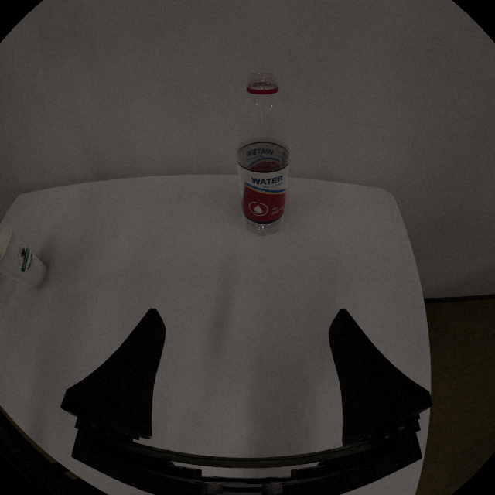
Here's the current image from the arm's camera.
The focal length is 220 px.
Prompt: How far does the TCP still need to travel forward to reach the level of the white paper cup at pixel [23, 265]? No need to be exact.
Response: Around 12 cm.

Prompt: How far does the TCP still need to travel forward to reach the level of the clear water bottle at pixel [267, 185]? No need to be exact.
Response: Around 17 cm.

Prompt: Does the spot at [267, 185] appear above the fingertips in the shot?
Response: Yes.

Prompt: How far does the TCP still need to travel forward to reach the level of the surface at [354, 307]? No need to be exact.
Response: Around 10 cm.

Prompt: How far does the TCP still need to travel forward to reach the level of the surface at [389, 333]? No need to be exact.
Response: Around 6 cm.

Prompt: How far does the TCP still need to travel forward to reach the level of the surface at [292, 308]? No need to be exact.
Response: Around 11 cm.

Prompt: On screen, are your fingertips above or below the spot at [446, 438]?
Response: Above.

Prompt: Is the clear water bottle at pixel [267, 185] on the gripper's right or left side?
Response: Right.

